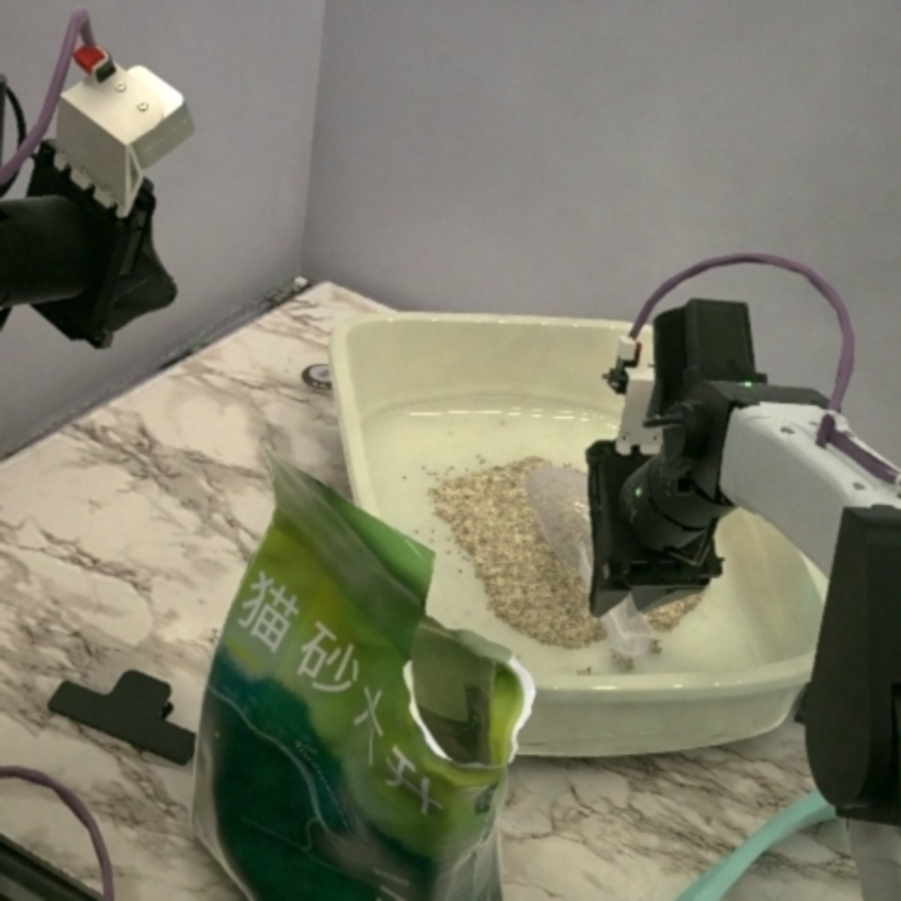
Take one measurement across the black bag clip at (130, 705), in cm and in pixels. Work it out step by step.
Real span: about 4.7 cm
Edges: (116, 739), (144, 673)
Apparent span = sqrt((144 - 116)^2 + (739 - 673)^2) = 72 px
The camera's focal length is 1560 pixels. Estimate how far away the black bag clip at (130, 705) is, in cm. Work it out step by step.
Distance from the camera = focal length * real span / apparent span = 1560 * 4.7 / 72 = 101.8 cm
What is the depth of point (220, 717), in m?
0.869
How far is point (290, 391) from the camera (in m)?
1.373
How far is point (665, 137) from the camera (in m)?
1.343
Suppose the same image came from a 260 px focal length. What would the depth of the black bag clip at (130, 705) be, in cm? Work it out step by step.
Distance from the camera = focal length * real span / apparent span = 260 * 4.7 / 72 = 17.0 cm
